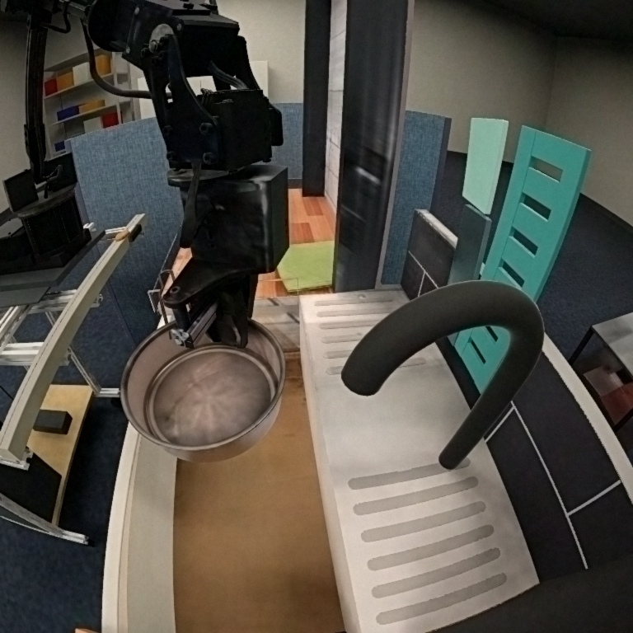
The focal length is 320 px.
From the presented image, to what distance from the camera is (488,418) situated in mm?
152

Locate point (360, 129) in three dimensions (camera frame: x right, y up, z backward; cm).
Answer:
(3.9, 16.3, -24.3)

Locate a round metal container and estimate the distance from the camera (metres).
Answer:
[204, 386], 0.191 metres

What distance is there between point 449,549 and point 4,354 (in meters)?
0.484

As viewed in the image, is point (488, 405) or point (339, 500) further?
point (339, 500)

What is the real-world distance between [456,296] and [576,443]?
0.409 ft

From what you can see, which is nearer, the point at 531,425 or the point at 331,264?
the point at 531,425

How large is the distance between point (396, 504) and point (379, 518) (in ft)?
0.051

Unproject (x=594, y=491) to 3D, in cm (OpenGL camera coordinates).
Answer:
(14.5, -9.1, -10.2)

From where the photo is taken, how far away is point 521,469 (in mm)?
166

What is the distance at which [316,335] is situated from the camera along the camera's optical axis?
0.994 feet

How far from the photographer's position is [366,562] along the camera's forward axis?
0.149m

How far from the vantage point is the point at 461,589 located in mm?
128

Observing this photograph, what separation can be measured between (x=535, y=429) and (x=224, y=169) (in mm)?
220

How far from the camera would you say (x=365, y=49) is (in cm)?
19.5

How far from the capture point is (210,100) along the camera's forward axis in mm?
96

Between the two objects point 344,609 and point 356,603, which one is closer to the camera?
point 356,603

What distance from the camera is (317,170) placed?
57.7 centimetres
